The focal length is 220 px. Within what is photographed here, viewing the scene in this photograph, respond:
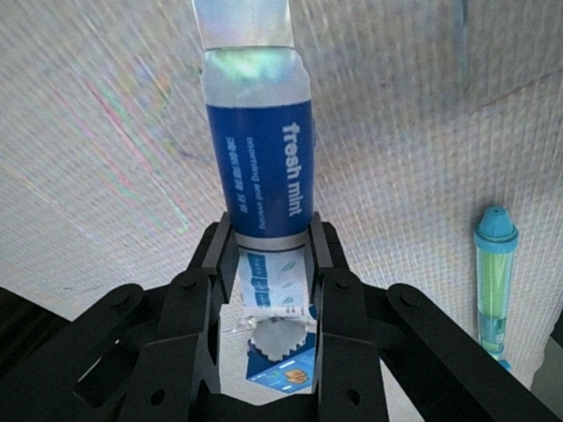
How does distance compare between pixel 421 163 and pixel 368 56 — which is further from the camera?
pixel 421 163

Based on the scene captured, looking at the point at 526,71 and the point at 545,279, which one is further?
the point at 545,279

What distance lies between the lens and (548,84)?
6.09 inches

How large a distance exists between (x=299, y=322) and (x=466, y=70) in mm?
217

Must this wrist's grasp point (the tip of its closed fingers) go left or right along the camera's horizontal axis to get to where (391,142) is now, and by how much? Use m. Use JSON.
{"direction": "right", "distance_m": 0.097}

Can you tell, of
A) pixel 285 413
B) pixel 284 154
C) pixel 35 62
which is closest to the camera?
pixel 285 413

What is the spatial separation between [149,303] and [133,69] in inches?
6.73

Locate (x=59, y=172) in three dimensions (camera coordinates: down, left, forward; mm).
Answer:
(-36, 211, 205)

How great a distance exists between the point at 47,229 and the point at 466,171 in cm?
44.3

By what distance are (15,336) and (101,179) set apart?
2.550ft

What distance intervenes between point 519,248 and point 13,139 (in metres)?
0.520

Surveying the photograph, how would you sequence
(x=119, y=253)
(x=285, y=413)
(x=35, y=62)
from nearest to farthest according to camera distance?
1. (x=285, y=413)
2. (x=35, y=62)
3. (x=119, y=253)

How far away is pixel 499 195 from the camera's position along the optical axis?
208 millimetres

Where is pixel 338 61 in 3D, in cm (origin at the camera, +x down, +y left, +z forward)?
(-10.4, -3.9, 15.0)

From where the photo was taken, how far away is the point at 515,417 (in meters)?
0.042

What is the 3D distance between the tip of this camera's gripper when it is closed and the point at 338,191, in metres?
0.123

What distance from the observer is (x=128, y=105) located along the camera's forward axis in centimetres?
16.9

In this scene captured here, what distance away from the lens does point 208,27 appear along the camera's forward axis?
51 mm

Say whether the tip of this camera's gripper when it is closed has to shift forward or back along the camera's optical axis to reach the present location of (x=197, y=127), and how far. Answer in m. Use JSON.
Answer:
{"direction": "forward", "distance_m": 0.071}

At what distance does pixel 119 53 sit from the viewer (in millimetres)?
150

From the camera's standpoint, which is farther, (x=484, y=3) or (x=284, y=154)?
(x=484, y=3)

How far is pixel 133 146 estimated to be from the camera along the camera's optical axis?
188 millimetres

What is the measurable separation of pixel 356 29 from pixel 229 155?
0.139 m

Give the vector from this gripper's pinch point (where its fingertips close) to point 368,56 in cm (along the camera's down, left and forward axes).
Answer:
(-11.7, -6.4, 4.2)

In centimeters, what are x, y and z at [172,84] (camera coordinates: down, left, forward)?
(-9.4, 8.1, 16.0)

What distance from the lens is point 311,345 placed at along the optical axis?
0.283m

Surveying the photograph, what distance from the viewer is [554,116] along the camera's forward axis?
166 millimetres
